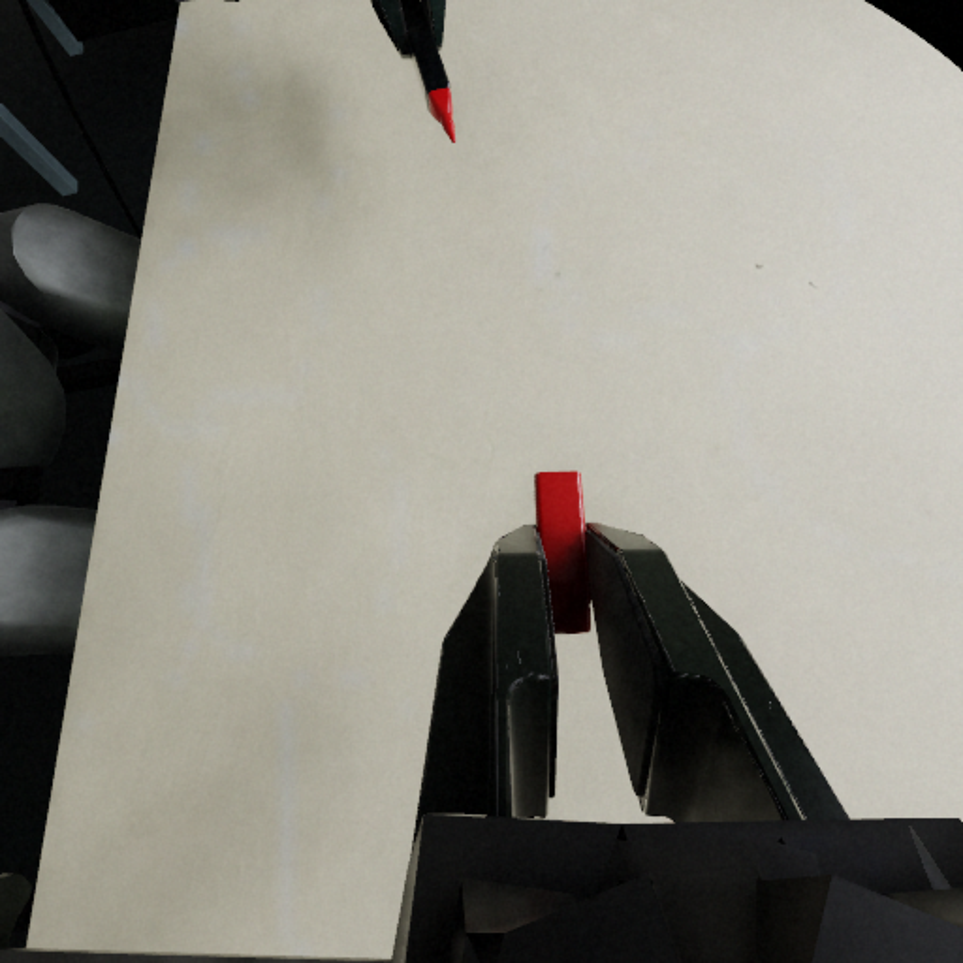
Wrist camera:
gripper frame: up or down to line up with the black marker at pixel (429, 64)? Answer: The gripper should go up.
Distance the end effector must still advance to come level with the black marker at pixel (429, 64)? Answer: Still 5.5 in.
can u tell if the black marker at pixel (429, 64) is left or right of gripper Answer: For the black marker at pixel (429, 64), it's left.
